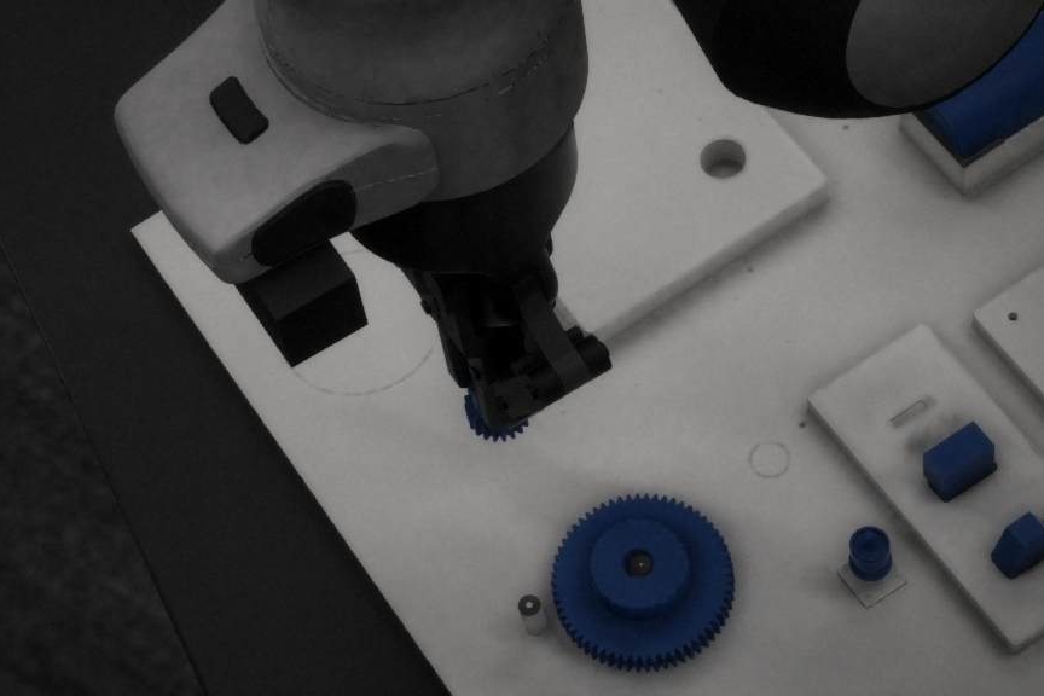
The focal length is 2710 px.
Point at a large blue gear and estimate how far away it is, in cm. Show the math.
Pixel: (659, 532)
Endpoints: (554, 605), (731, 560)
Apparent span = √((731 - 554)² + (605 - 560)²) = 183 px
Physical span ≈ 6.2 cm
Distance from the camera = focal length × physical span / apparent span = 2710 × 6.2 / 183 = 91.8 cm
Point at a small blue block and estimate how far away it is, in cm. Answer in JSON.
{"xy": [1016, 550], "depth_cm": 89.2}
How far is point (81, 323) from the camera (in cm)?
102.8
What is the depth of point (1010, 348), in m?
0.942
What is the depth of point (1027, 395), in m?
0.943
